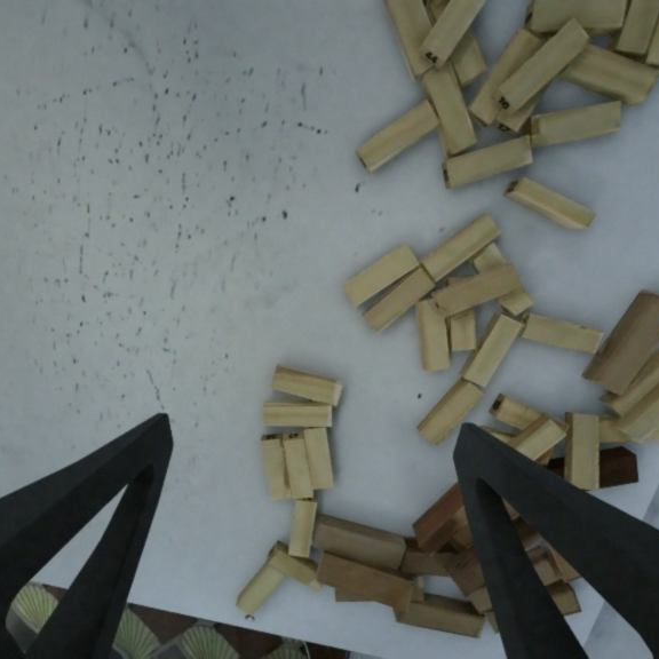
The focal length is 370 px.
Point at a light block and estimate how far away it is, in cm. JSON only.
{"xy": [378, 150], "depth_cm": 23.2}
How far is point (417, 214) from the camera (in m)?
0.247
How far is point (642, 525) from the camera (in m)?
0.060
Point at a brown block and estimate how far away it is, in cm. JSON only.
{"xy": [388, 585], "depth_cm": 27.9}
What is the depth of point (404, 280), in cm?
24.7
